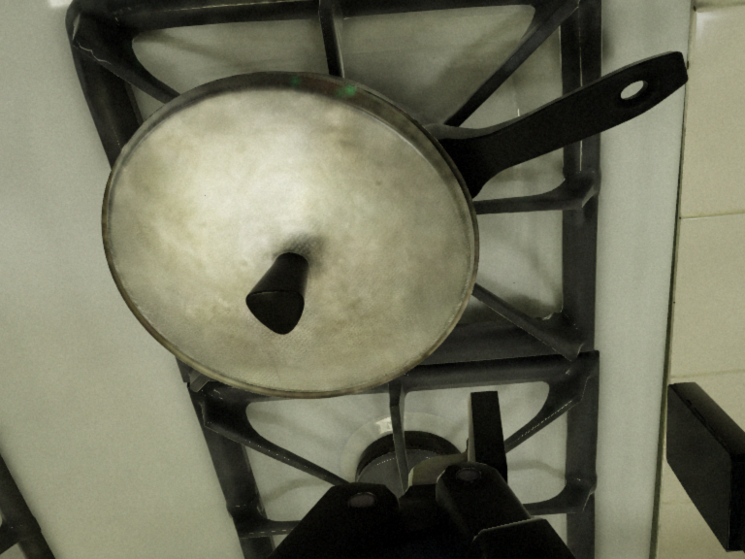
the silver pot lid real width: 6.0 inches.
